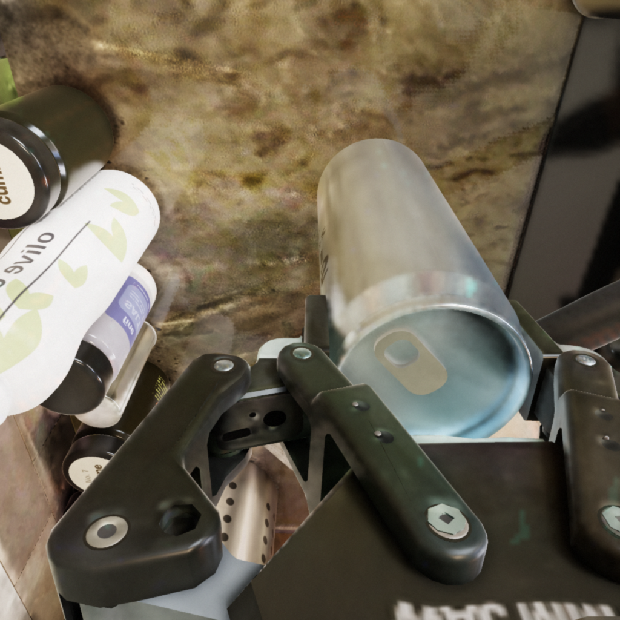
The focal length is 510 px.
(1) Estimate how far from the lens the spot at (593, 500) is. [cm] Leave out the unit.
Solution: 7.7
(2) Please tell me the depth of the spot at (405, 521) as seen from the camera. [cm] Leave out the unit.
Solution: 7.3
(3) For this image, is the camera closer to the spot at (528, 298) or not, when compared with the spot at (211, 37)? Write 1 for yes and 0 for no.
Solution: 0
